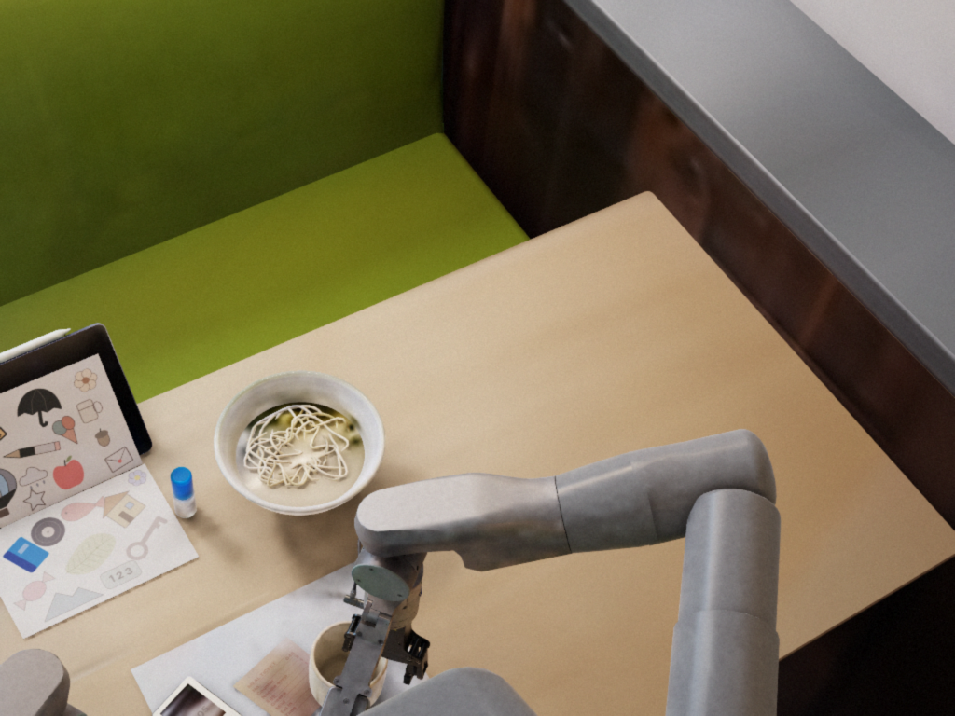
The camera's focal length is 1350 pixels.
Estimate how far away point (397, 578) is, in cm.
124.6
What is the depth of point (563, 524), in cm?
123.6
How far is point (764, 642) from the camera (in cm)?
111.8
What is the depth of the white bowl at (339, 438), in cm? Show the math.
Actual size ~ 20.6 cm
Edges: (226, 405), (372, 478)
Apparent size = sqrt((372 - 226)**2 + (478 - 405)**2) = 163 px
Depth = focal length * actual size / apparent size = 1350 * 20.6 / 163 = 170.6 cm
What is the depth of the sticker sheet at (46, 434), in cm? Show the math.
Actual size ~ 15.3 cm
Edges: (25, 383), (72, 495)
Apparent size = sqrt((72 - 25)**2 + (495 - 383)**2) = 121 px
Depth = focal length * actual size / apparent size = 1350 * 15.3 / 121 = 170.7 cm
